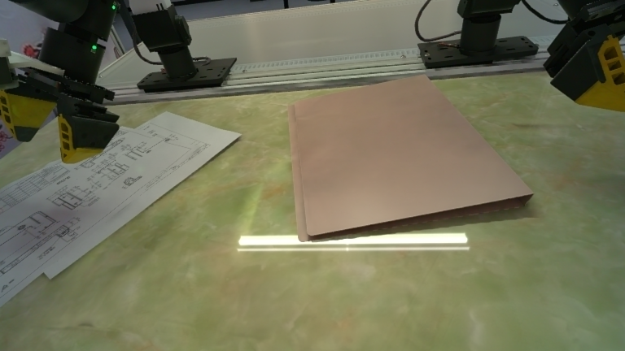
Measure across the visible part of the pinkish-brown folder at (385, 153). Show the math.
Physical size ≈ 24.8 cm
Opposite edges: (292, 169), (484, 138)
Size in the image = √((484 − 292)² + (169 − 138)²) = 194 px
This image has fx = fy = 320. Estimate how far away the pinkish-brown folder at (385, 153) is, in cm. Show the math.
Distance = focal length × physical size / size in the image = 320 × 24.8 / 194 = 40.9 cm
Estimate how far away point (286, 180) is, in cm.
41.7
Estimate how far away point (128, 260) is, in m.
0.35
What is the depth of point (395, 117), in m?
0.47
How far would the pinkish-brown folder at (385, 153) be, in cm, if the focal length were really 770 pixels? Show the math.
Distance = focal length × physical size / size in the image = 770 × 24.8 / 194 = 98.4 cm
